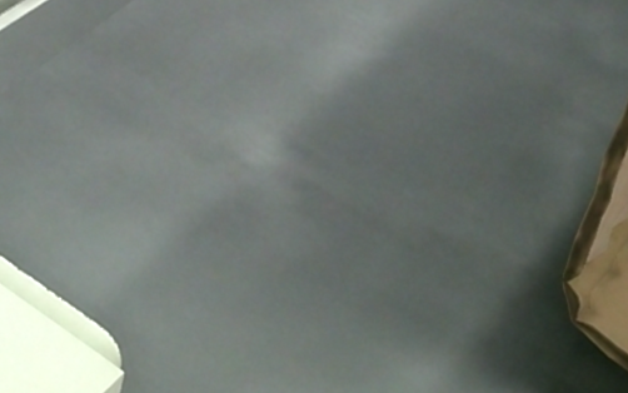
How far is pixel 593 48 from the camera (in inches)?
8.91

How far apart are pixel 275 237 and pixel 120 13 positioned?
51 millimetres

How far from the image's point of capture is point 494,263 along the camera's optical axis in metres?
0.182

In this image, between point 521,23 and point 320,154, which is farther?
point 521,23

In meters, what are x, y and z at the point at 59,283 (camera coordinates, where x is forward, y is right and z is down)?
(0.160, -0.033, 0.011)

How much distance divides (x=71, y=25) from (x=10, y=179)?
0.132 feet

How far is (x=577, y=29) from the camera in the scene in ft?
0.752

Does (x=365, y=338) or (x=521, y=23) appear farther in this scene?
(x=521, y=23)

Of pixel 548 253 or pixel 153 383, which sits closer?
pixel 153 383

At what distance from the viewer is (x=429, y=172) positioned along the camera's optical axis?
19.3 cm

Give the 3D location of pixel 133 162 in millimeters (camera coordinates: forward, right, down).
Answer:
(179, -26, -5)

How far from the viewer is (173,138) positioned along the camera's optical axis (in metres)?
0.185

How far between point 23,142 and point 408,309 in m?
0.059

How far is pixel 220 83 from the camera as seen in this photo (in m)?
0.196

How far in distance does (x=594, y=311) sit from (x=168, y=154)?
6.3 centimetres

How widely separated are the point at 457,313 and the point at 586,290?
19 millimetres

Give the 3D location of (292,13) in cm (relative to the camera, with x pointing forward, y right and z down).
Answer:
(21.3, -0.4, -3.1)

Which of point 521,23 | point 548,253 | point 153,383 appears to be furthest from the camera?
point 521,23

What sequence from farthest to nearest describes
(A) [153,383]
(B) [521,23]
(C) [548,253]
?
(B) [521,23] > (C) [548,253] > (A) [153,383]

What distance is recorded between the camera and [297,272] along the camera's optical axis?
0.564ft

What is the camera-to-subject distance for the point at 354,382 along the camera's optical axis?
0.161 metres

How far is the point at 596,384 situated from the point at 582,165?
0.044m

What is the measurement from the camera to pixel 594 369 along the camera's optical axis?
0.172 meters
